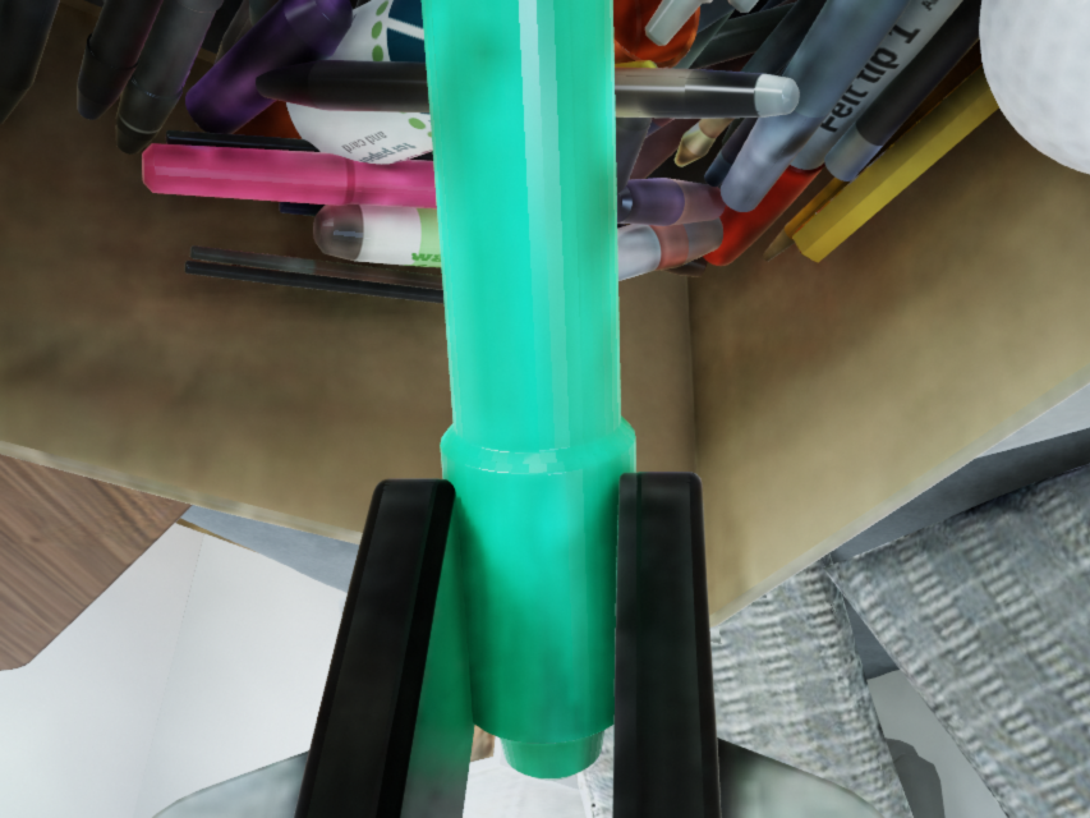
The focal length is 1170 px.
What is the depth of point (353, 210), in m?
0.215
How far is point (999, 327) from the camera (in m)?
0.196
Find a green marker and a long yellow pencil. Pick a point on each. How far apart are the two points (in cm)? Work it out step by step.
Green marker: pixel (536, 235), depth ~ 8.5 cm
Long yellow pencil: pixel (918, 152), depth ~ 20.1 cm
Gap in the image plane ~ 6.2 cm
Depth gap = 20.1 - 8.5 = 11.6 cm
Straight-line distance = sqrt(gap in the image plane**2 + depth gap**2) = sqrt(6.2**2 + 11.6**2) = 13.2 cm
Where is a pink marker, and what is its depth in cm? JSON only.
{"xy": [239, 182], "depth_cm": 20.0}
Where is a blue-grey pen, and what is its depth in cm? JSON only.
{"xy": [841, 23], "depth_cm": 17.8}
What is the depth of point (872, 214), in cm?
21.2
